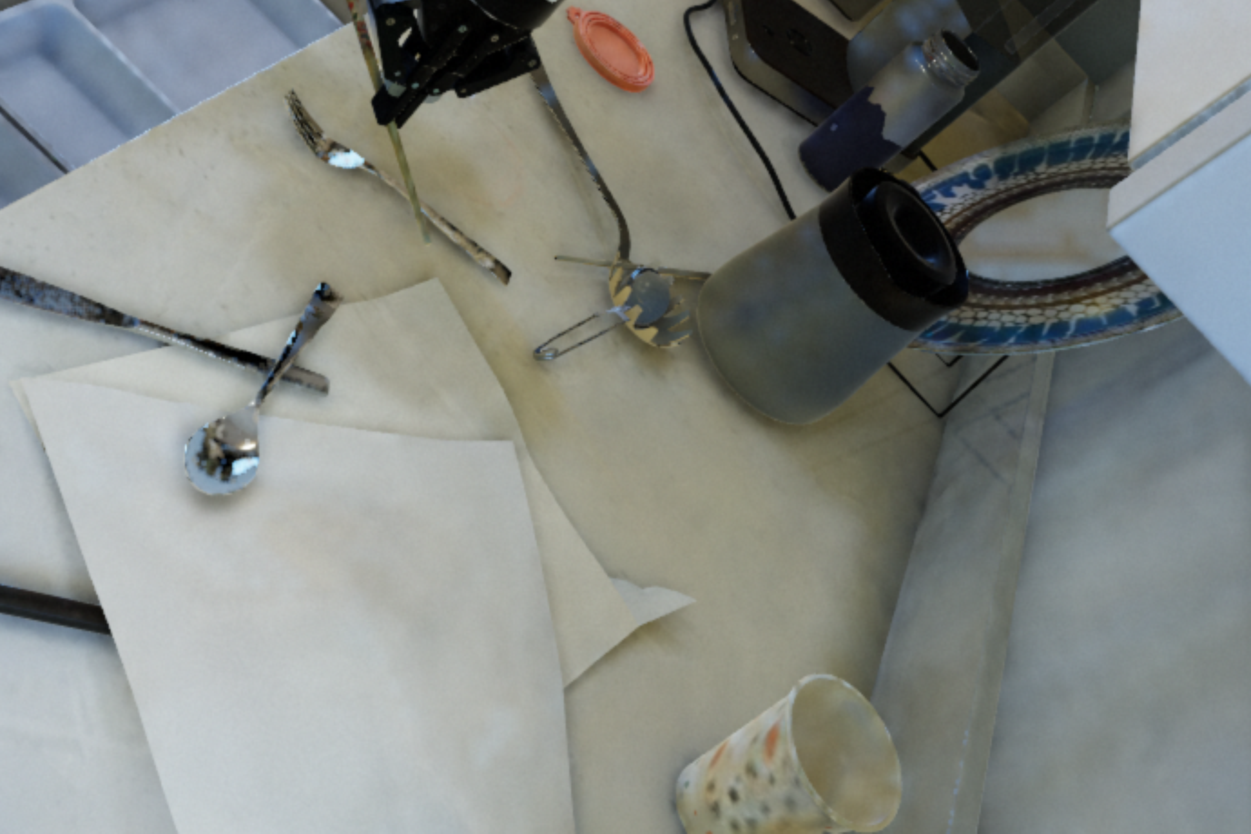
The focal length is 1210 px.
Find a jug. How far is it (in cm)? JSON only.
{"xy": [824, 298], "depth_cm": 91.8}
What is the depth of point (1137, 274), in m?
0.99
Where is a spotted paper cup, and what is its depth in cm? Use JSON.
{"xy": [833, 746], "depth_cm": 72.3}
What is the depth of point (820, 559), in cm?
94.7
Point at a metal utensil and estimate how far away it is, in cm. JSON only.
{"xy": [649, 298], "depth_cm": 92.6}
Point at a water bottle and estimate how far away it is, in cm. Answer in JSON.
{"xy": [880, 106], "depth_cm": 121.7}
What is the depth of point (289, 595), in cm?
59.4
